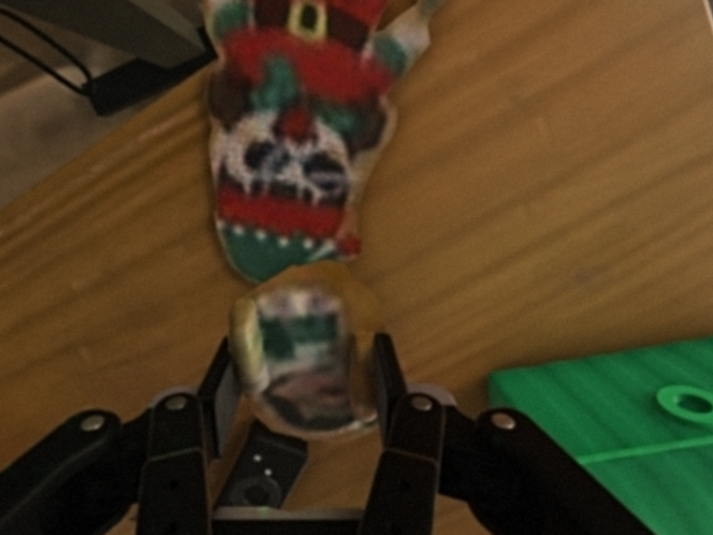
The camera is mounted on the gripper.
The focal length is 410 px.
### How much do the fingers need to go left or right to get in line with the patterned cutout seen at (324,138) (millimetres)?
right 6 millimetres

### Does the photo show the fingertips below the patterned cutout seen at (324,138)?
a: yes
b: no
a

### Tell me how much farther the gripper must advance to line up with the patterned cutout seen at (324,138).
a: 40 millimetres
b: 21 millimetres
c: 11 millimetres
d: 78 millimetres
a

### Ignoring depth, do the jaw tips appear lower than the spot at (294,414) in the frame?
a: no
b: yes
a

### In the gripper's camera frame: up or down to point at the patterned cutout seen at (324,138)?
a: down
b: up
b

